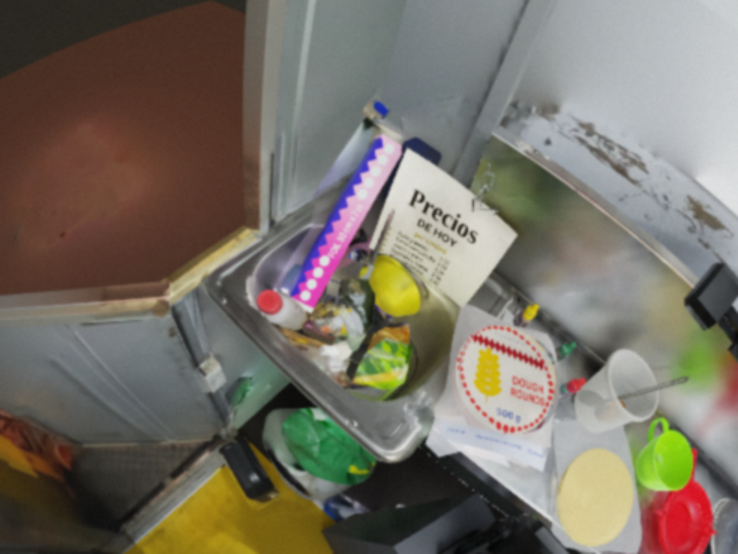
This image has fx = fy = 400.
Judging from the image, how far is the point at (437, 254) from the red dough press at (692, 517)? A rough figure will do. 70 cm
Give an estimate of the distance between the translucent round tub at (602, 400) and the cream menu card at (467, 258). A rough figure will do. 31 cm
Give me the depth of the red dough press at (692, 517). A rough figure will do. 48 cm
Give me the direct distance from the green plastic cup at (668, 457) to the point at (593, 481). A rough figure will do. 19 cm
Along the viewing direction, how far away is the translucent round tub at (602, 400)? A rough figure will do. 51 cm
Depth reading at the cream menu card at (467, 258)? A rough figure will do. 63 cm
